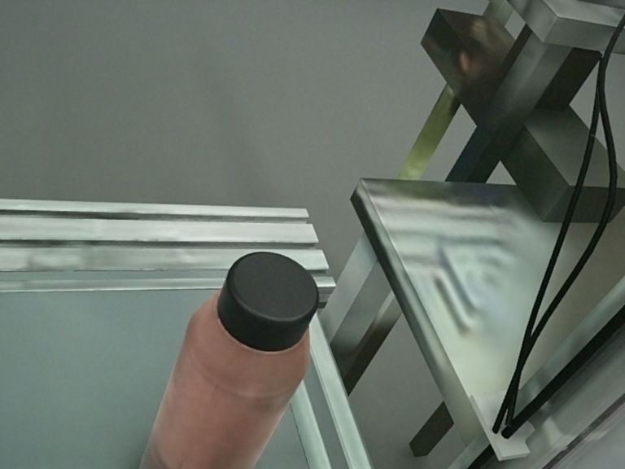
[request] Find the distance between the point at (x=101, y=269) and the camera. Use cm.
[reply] 52.7 cm
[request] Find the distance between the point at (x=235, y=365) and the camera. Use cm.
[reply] 31.6 cm
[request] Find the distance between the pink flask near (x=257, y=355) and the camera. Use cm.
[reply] 31.3 cm
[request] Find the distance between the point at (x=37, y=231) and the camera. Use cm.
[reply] 53.2 cm
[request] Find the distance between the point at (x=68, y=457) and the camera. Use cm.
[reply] 42.5 cm
